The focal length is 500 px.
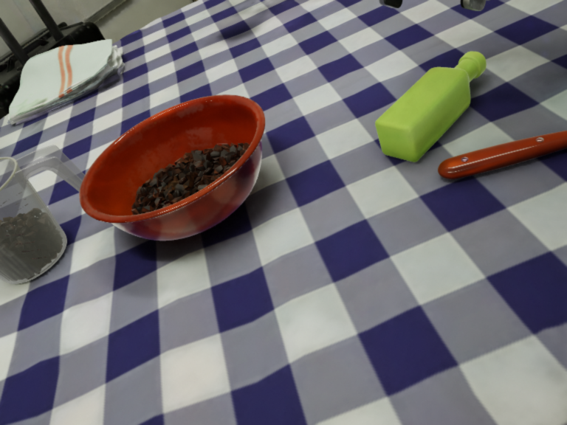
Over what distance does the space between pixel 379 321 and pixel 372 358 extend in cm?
2.5

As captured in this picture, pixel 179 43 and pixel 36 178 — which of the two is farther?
pixel 179 43

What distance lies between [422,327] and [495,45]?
1.041ft

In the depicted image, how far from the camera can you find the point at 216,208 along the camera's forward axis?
0.373 meters

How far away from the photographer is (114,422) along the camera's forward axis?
30.3cm

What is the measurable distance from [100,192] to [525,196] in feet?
1.072

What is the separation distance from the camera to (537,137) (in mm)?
346

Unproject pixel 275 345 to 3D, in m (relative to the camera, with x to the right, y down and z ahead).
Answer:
(-0.005, 0.081, 0.305)

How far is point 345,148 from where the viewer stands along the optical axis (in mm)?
431

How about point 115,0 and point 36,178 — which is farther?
point 115,0

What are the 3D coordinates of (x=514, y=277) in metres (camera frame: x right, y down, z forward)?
(0.131, 0.037, 0.284)

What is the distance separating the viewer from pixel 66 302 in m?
0.403

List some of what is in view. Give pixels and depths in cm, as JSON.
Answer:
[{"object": "green bottle", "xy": [428, 97], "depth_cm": 38.4}, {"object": "red bowl", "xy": [215, 114], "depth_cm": 46.4}, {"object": "white towel", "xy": [97, 66], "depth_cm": 75.8}, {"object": "spoon", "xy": [554, 140], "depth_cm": 34.0}]

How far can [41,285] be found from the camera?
1.418 ft

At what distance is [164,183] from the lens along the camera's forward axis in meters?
0.444

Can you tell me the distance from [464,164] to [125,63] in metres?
0.622

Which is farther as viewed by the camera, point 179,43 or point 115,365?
point 179,43

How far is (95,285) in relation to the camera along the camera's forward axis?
40.6cm
